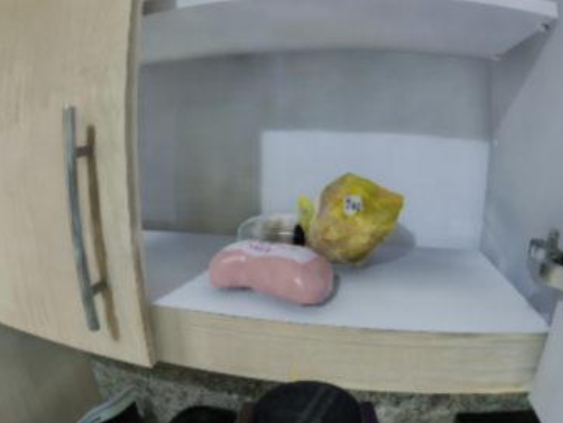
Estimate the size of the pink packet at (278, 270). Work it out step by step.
Actual size ≈ 12.1 cm
Edge pixels: (215, 257), (331, 281)
Size in the image = √((331 - 215)² + (281 - 257)²) = 118 px
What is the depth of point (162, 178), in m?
0.598
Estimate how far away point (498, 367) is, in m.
0.298
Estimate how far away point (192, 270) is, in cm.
43.4
